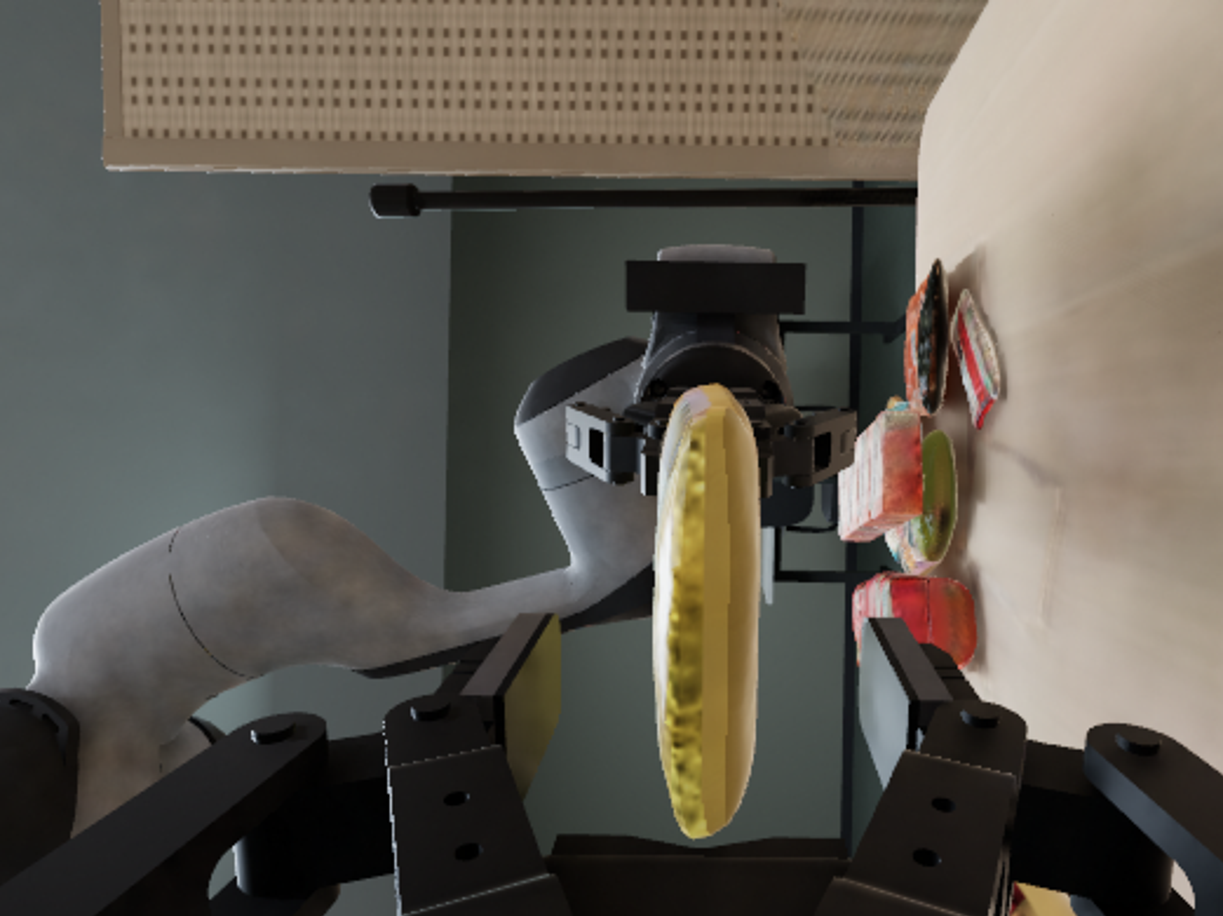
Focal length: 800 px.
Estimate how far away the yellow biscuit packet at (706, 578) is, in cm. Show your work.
Actual size ≈ 9.9 cm
Opposite edges: (700, 838), (712, 385)
Size in the image = √((712 - 700)² + (838 - 385)²) = 453 px
Distance = focal length × actual size / size in the image = 800 × 9.9 / 453 = 17.5 cm
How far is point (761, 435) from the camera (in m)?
0.303
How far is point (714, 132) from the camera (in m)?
0.966
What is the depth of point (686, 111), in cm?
96.6
